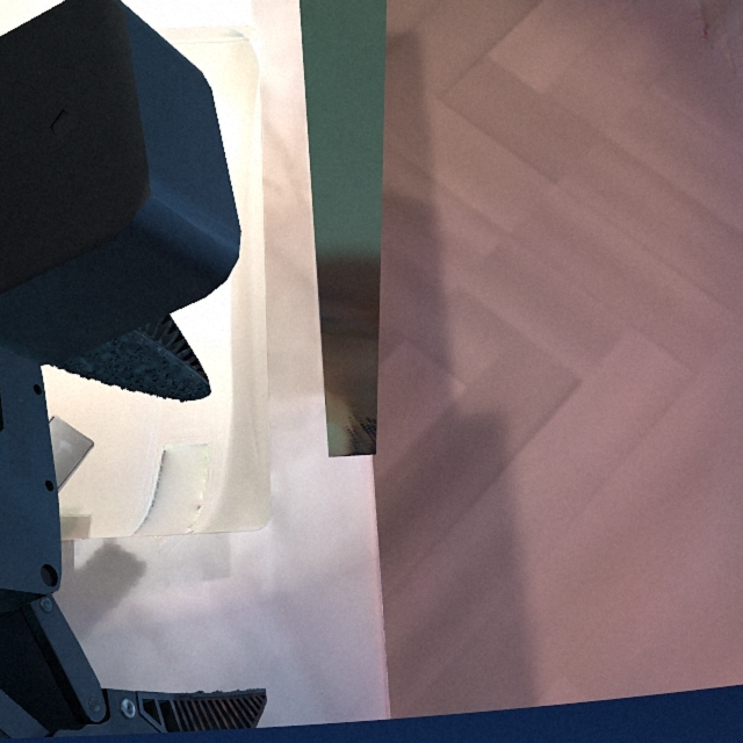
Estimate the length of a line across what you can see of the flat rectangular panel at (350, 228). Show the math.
Real span ≈ 3.4 cm
Edge pixels: (313, 228), (381, 228)
Span in pixels = 381 - 313 = 68 px
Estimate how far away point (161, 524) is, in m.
1.258
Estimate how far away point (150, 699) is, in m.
0.337
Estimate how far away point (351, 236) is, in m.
0.682
